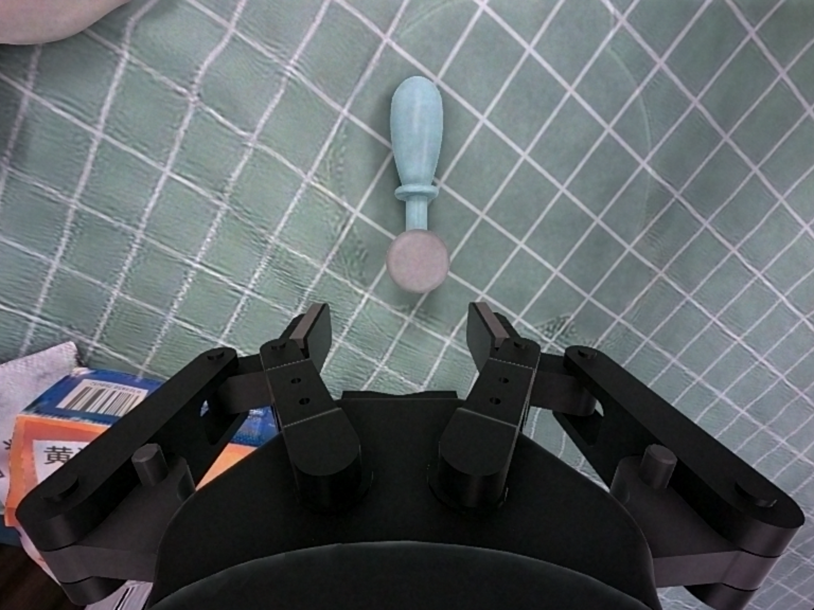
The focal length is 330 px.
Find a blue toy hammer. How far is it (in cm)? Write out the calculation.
Location: (418, 131)
Edges: (418, 76), (418, 293)
Apparent size = 293 − 76 = 217 px
True size ≈ 12.4 cm
Depth = focal length × true size ÷ apparent size = 330 × 12.4 ÷ 217 = 18.9 cm
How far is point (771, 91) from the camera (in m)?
0.227
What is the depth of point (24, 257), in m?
0.219
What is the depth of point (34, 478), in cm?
19.6
